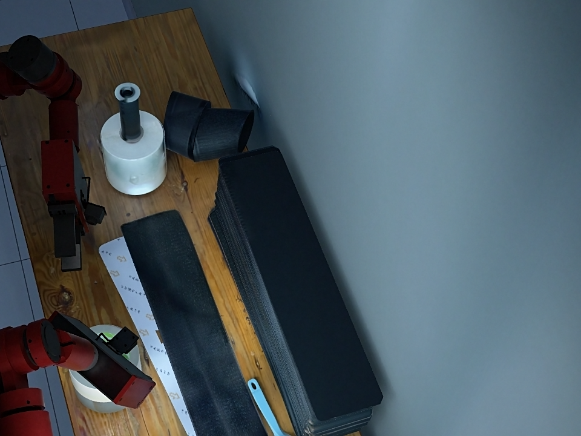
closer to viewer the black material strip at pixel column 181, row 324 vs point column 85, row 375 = point column 85, row 375
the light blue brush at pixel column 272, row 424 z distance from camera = 163cm
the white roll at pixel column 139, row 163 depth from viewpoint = 177cm
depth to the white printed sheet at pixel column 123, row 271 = 176cm
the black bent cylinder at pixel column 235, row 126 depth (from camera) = 184cm
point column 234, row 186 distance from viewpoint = 167cm
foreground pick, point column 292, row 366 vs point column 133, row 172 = point column 292, row 366
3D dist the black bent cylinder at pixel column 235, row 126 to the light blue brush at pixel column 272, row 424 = 52cm
